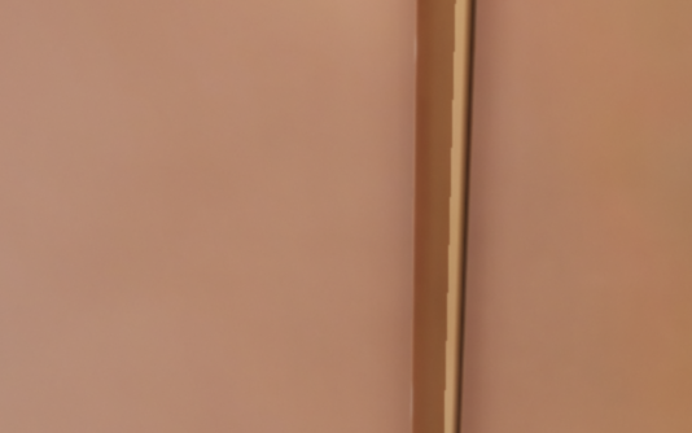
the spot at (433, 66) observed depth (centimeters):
13.3
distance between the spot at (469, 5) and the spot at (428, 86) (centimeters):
0.8
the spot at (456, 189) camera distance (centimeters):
13.8
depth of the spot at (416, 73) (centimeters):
13.5
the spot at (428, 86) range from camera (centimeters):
13.4
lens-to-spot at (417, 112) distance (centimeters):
13.6
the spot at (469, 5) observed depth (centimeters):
13.1
